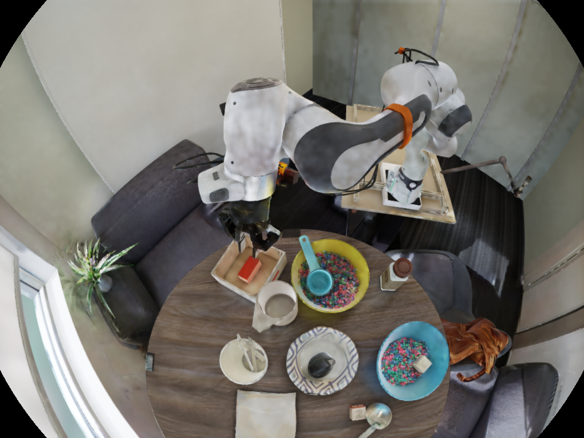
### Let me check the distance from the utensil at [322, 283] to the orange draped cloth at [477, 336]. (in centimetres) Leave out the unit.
70.5

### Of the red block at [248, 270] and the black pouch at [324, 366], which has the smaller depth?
black pouch

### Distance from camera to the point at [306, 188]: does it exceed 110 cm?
Yes

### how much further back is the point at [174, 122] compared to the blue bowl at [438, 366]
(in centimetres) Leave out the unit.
95.4

